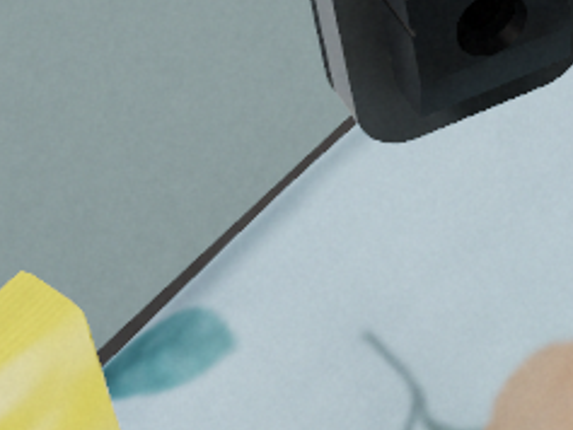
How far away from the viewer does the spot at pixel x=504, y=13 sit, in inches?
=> 12.9in
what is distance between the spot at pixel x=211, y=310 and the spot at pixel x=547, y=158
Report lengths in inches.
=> 2.5in
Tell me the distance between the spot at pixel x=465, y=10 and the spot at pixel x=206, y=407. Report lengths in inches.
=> 12.1in
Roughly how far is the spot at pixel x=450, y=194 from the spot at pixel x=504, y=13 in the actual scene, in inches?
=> 11.6in
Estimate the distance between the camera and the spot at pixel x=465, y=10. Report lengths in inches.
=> 13.0in
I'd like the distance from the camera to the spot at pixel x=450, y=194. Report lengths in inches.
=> 24.5in
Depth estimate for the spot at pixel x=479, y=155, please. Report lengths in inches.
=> 24.5in
